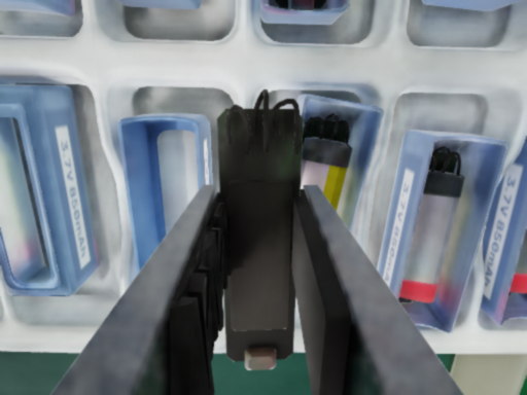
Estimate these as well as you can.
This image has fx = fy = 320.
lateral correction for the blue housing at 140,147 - left
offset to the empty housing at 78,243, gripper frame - left 73 millimeters, down 27 millimeters and forward 38 millimeters
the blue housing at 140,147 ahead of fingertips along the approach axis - 42 millimeters
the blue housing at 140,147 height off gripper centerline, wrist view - up 11 millimeters
